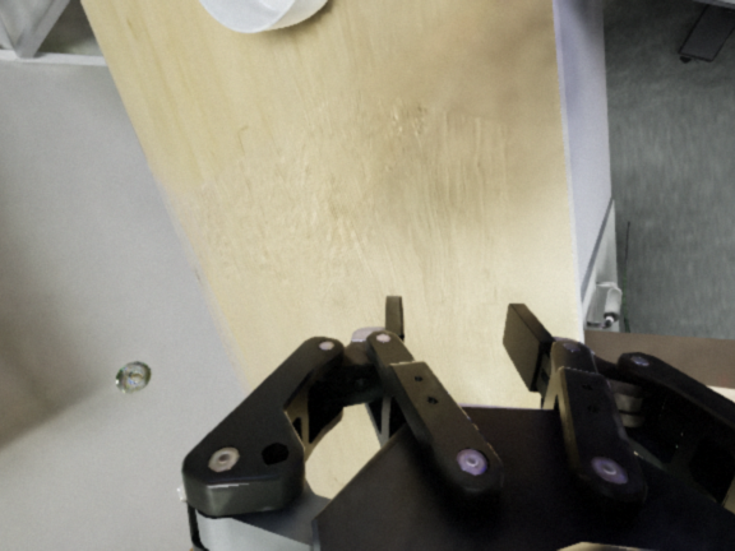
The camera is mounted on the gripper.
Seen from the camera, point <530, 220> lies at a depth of 32.2 centimeters.
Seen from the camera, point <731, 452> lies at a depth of 8.4 centimeters.
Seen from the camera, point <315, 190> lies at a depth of 45.7 centimeters.
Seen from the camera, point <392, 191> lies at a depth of 39.4 centimeters.
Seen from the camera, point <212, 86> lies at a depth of 49.2 centimeters.
